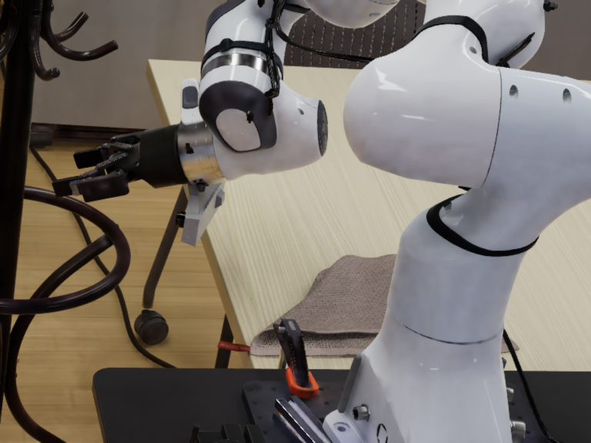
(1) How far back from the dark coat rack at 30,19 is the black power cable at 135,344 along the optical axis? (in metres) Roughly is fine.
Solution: About 1.2 m.
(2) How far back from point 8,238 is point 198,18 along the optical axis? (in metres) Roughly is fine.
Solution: About 1.6 m.
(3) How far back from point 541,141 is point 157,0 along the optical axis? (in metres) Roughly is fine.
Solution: About 2.4 m.
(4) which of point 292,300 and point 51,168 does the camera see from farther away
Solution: Farther: point 51,168
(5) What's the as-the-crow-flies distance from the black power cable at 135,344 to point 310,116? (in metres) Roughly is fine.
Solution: About 1.4 m apart.
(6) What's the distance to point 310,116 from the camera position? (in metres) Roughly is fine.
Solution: About 2.3 m.
